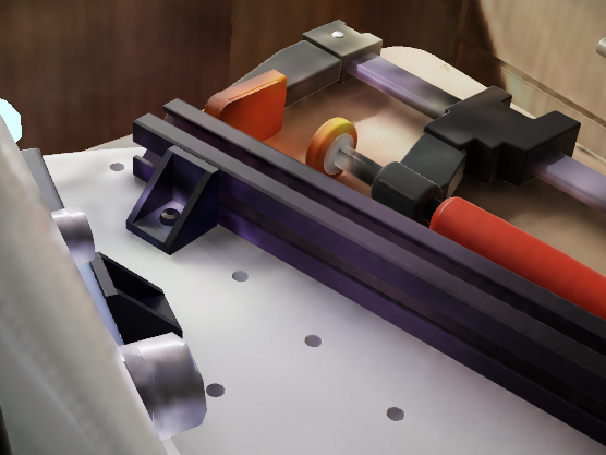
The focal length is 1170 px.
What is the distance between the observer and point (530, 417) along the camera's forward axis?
368mm

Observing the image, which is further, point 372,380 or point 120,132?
point 120,132

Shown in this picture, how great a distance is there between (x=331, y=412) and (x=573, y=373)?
0.245 feet

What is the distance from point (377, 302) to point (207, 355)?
0.201ft

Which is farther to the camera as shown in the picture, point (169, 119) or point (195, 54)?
point (195, 54)

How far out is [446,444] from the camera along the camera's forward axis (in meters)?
0.36

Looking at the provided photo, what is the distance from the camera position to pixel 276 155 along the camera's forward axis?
42.8cm

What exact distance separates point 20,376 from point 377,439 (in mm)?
172

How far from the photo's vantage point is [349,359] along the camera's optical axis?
1.254ft

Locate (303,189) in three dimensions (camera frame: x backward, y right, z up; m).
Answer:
(-0.422, 0.000, 0.014)

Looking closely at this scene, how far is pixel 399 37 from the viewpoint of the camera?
938mm

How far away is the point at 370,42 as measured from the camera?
0.54 m

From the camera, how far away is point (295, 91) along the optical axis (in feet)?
1.66

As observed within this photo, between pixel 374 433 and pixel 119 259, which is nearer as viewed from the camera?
pixel 374 433

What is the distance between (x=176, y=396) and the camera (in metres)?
0.25

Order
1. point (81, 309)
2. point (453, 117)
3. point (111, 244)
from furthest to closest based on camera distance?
1. point (453, 117)
2. point (111, 244)
3. point (81, 309)

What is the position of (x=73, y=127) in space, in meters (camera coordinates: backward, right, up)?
(-0.822, -0.162, 0.071)

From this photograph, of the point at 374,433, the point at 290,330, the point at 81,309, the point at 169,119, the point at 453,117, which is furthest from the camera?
the point at 453,117

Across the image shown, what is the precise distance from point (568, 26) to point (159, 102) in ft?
0.98

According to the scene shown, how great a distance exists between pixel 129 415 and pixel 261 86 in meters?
0.28

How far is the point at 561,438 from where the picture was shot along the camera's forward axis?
362 mm

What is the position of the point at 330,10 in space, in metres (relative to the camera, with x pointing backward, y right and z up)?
(-0.939, 0.022, 0.174)

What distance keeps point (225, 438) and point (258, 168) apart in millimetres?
118
